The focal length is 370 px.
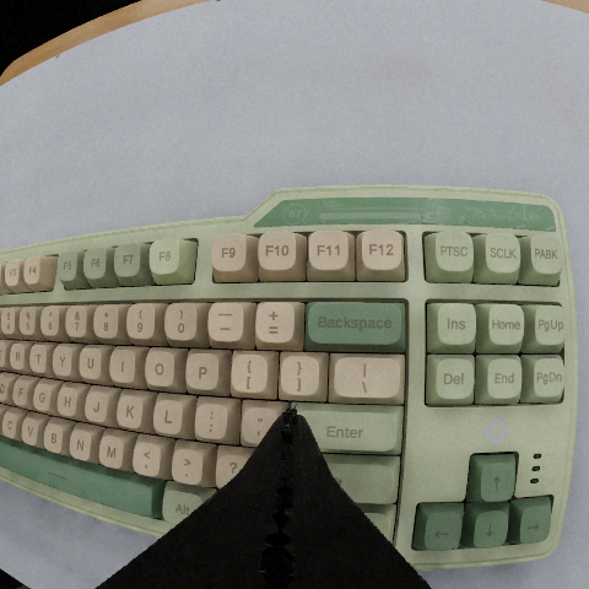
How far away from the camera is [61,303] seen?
168 mm

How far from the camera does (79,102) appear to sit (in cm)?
26.0

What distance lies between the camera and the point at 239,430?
0.448 ft

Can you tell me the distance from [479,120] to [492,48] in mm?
82

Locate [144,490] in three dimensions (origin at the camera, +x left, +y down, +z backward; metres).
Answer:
(0.062, 0.080, -0.130)

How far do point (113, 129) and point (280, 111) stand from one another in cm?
12.7

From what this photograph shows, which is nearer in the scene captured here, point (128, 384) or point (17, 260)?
point (128, 384)

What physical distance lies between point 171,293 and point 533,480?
16.6 centimetres

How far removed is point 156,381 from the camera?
140 millimetres

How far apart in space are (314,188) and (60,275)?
12.7 cm

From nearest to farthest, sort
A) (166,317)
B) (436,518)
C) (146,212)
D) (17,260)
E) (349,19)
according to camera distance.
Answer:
(436,518) < (166,317) < (17,260) < (146,212) < (349,19)

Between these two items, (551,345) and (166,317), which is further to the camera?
(166,317)

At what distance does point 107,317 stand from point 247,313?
0.212ft

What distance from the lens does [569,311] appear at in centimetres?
12.0

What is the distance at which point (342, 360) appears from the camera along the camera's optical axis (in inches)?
5.05

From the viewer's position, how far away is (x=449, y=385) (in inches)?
4.71

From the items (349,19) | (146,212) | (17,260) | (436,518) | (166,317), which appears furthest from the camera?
(349,19)

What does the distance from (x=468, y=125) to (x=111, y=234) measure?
0.200m

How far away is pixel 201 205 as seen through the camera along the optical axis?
0.647 feet

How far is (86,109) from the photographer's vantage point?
0.253 metres

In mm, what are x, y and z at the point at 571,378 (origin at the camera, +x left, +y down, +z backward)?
(-108, 30, -115)

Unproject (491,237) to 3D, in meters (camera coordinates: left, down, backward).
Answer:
(-0.071, -0.022, -0.122)

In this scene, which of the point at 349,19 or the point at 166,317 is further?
the point at 349,19
